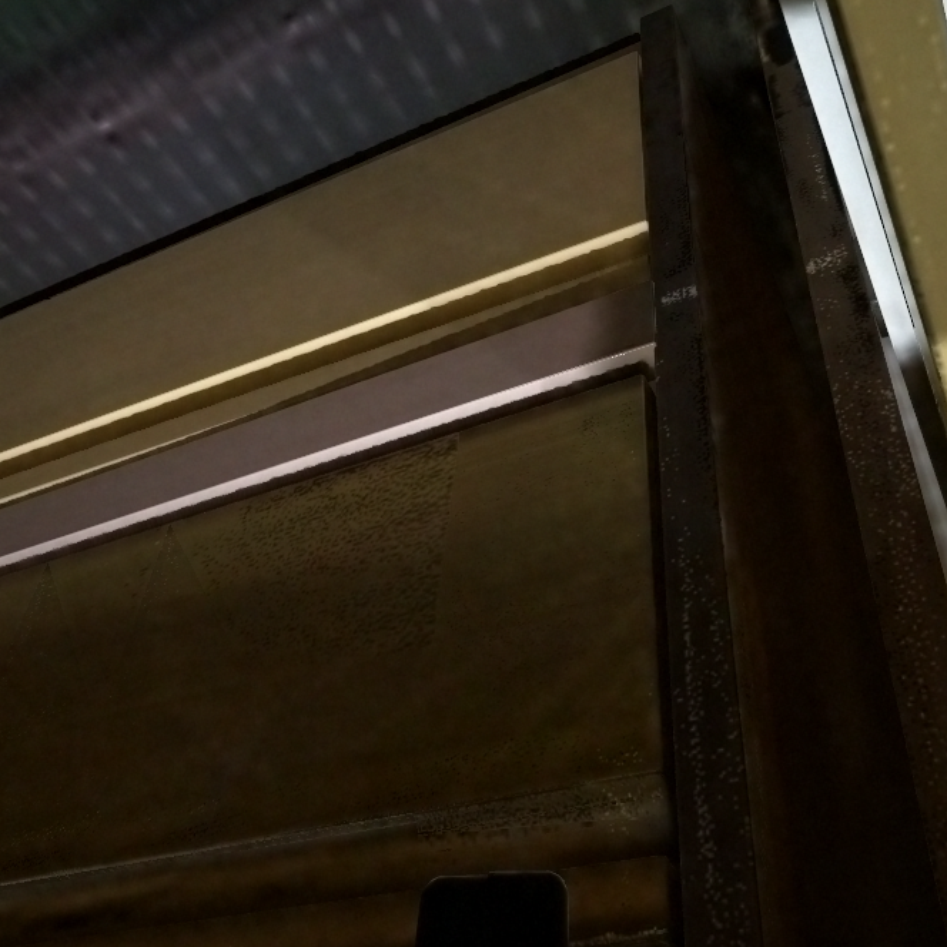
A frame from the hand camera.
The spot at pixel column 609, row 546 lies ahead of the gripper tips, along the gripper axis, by 21.6 cm.
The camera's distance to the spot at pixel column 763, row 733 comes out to 29.7 cm.
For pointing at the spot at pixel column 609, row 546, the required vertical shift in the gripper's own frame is down.
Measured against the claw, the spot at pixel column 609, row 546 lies right.
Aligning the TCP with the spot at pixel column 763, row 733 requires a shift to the right.
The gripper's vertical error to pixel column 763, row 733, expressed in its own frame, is 13.2 cm down.
